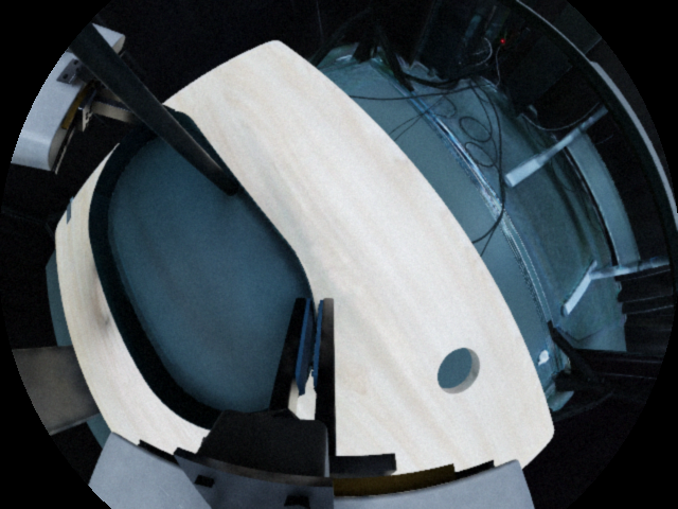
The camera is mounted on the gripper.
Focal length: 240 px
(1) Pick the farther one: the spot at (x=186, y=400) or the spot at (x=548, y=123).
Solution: The spot at (x=548, y=123)
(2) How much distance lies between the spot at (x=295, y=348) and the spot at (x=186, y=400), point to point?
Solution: 0.124 m
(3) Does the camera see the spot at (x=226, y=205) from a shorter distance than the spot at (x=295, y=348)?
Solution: No
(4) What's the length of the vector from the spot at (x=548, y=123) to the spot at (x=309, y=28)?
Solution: 1.563 m
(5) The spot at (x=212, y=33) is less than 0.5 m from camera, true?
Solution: No
